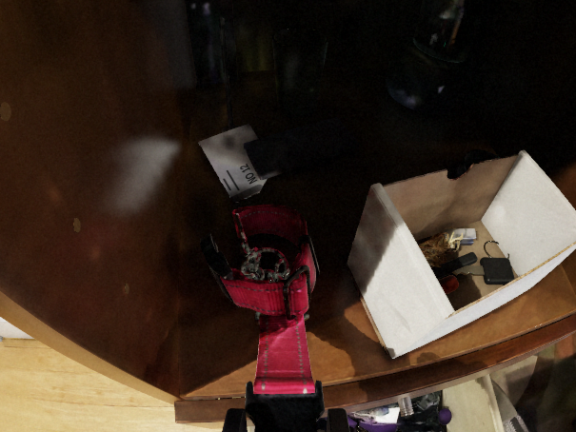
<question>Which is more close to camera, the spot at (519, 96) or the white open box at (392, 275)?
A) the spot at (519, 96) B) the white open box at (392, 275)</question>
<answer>B) the white open box at (392, 275)</answer>
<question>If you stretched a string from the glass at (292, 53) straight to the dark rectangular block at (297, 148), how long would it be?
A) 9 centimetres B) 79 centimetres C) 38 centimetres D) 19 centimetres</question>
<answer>A) 9 centimetres</answer>
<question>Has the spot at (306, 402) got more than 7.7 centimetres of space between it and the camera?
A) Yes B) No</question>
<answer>A) Yes</answer>
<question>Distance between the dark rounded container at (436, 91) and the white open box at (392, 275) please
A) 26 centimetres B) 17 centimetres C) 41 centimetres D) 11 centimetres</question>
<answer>A) 26 centimetres</answer>
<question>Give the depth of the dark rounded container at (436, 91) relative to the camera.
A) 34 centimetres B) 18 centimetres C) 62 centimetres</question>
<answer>A) 34 centimetres</answer>
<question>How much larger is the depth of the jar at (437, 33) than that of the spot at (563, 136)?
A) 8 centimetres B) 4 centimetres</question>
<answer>A) 8 centimetres</answer>
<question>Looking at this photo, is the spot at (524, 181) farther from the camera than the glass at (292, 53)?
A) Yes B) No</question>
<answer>B) No</answer>
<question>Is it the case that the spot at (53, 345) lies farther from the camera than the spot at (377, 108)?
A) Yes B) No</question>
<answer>B) No</answer>
